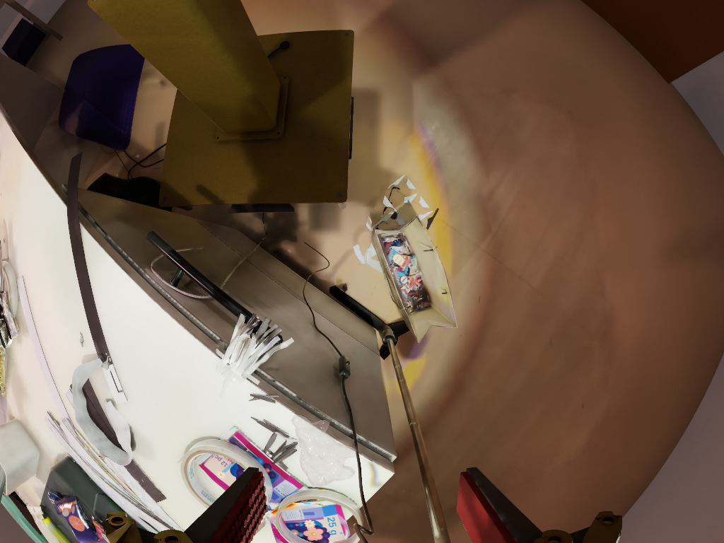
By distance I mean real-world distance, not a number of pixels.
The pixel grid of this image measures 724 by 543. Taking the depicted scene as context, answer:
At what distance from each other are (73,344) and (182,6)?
1.397ft

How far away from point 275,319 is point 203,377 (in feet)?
0.643

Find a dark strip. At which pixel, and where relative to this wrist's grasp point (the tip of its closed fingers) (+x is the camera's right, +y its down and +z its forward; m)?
[147,484], offset (-0.243, 0.143, 0.132)

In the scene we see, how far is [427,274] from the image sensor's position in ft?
2.884

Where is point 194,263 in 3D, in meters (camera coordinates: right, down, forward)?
(-0.236, -0.011, 0.427)

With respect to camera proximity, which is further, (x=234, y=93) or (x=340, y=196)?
(x=340, y=196)

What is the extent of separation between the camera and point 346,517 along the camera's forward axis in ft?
0.870

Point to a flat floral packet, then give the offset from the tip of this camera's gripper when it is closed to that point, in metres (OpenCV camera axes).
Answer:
(276, 474), offset (-0.080, 0.091, 0.130)

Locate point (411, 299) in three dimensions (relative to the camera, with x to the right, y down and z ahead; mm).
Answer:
(145, 82, 968)

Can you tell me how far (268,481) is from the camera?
25.6 cm

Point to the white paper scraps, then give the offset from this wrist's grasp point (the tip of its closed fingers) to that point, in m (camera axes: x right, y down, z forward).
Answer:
[245, 355], offset (-0.098, -0.027, 0.130)

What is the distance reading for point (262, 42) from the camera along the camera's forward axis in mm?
734

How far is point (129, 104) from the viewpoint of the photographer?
1009mm

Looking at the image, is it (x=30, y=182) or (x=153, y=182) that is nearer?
(x=30, y=182)

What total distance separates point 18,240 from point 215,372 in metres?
0.345

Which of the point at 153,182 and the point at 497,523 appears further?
the point at 153,182

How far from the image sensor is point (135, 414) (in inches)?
10.44

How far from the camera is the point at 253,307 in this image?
437 mm

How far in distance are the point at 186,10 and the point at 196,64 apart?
13.7 cm

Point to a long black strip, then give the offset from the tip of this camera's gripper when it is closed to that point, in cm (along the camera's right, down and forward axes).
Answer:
(102, 355), offset (-27.1, -1.0, 13.1)

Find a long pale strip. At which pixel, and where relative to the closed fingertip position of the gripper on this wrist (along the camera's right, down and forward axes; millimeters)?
(35, 336), offset (-406, -17, 131)

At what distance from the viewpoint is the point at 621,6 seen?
2.786ft

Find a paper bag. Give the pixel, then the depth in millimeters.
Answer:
(436, 288), 819 millimeters
